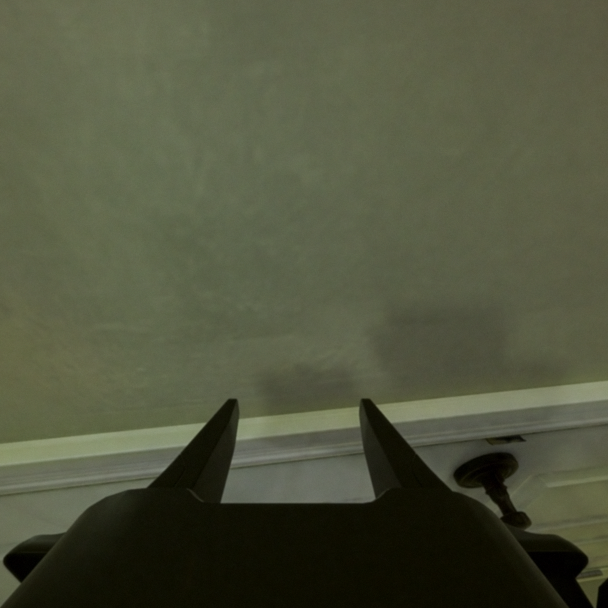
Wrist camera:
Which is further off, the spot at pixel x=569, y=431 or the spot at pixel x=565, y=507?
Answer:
the spot at pixel x=565, y=507
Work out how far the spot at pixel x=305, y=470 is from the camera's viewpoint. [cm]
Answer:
approx. 27.9 centimetres
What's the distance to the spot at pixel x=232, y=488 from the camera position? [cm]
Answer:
approx. 28.3 centimetres
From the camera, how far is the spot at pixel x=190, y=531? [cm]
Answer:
approx. 2.5 centimetres
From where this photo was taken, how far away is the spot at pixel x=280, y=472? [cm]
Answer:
approx. 27.5 centimetres
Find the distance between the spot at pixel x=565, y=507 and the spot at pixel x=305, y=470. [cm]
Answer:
approx. 44.3 centimetres
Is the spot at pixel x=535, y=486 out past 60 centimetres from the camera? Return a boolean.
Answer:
false
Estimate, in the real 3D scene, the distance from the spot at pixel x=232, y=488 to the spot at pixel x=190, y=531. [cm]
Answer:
approx. 30.9 centimetres
